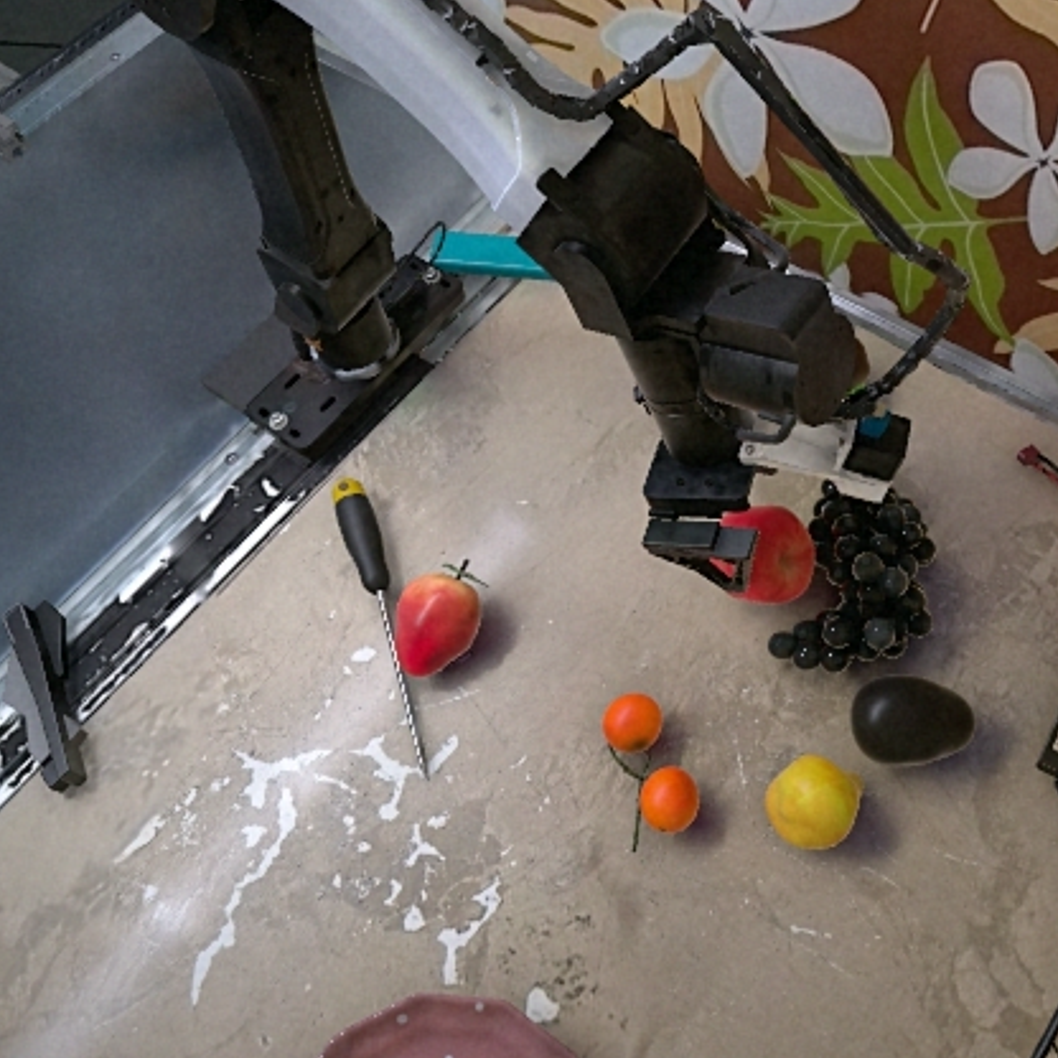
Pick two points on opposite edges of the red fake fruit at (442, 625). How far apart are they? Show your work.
Real size ≈ 6.1 cm
Endpoints: (412, 581), (462, 653)
Size in pixels = √((462 - 412)² + (653 - 581)²) = 88 px
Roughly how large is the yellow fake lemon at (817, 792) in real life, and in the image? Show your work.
Real size ≈ 5.9 cm
Endpoints: (790, 844), (834, 763)
Size in pixels = √((834 - 790)² + (844 - 763)²) = 92 px
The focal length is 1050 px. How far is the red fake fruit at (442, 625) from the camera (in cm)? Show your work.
Depth = focal length × real size / size in pixels = 1050 × 6.1 / 88 = 72.8 cm
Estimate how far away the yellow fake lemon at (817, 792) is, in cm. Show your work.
Depth = focal length × real size / size in pixels = 1050 × 5.9 / 92 = 67.3 cm
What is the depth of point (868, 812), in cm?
68.2
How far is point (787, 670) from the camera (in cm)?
73.1
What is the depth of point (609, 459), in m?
0.82
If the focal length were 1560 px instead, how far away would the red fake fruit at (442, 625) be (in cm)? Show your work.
Depth = focal length × real size / size in pixels = 1560 × 6.1 / 88 = 108.1 cm
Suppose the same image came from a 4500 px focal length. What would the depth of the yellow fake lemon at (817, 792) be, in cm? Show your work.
Depth = focal length × real size / size in pixels = 4500 × 5.9 / 92 = 288.6 cm
